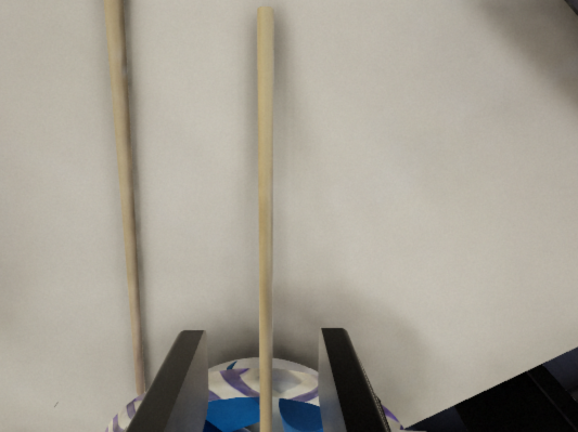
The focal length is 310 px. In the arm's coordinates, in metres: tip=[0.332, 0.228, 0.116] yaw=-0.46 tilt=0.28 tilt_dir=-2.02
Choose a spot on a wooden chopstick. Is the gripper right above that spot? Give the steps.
Wooden chopstick: pixel (262, 50)
Going straight down, the gripper lands at: (268, 281)
Error right in the image ≈ -0.001 m
Error up in the image ≈ 0.072 m
Image right, in the arm's axes = (cos(yaw), sin(yaw)) = (cos(-0.46), sin(-0.46)) = (0.896, -0.444)
Image up, in the arm's axes = (-sin(yaw), cos(yaw)) = (0.444, 0.896)
Move = error right × image right + error up × image up = -0.001 × (0.896, -0.444) + 0.072 × (0.444, 0.896) = (0.031, 0.065) m
Goal = tip + move = (0.332, 0.228) + (0.031, 0.065) = (0.363, 0.293) m
Distance to move = √(0.031² + 0.065²) = 0.072 m
Lined up (within 0.02 m)? 0.072 ≥ 0.02, so no
